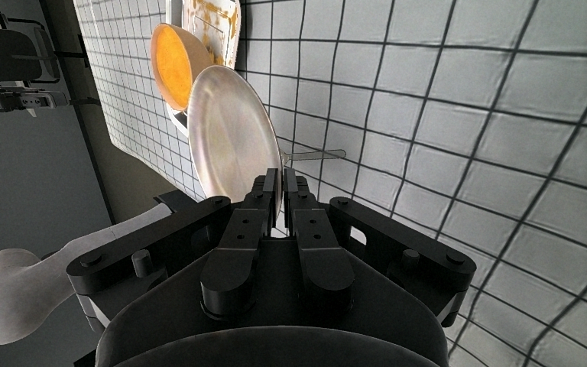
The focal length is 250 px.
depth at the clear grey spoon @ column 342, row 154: 27.4 cm
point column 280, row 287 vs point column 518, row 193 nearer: point column 280, row 287
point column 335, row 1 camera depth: 23.4 cm
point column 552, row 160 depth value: 16.7 cm
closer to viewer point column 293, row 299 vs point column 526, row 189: point column 293, row 299
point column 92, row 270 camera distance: 7.1 cm
